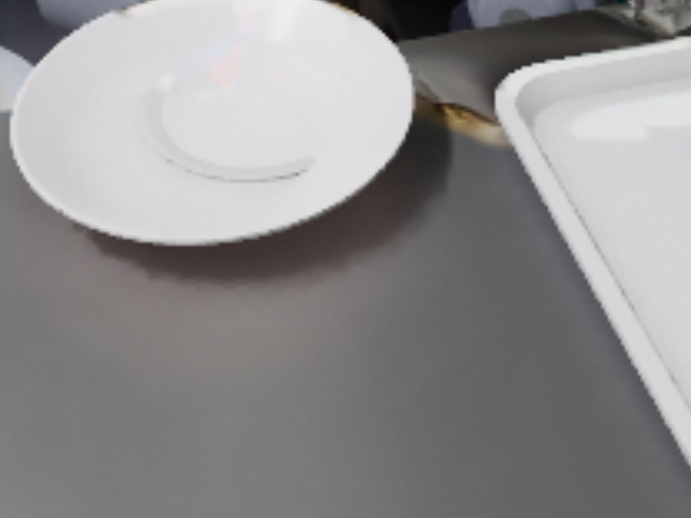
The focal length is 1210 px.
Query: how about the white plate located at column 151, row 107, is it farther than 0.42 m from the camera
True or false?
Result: true
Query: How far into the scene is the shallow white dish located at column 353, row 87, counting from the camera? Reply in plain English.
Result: The picture puts the shallow white dish located at column 353, row 87 at a depth of 0.621 m.
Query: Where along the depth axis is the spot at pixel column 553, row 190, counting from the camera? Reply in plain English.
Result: Relative to the camera, the spot at pixel column 553, row 190 sits at a depth of 0.575 m.
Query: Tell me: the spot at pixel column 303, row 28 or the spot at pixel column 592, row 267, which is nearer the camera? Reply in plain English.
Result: Checking the spot at pixel column 303, row 28 against the spot at pixel column 592, row 267, the one with less depth is the spot at pixel column 592, row 267.
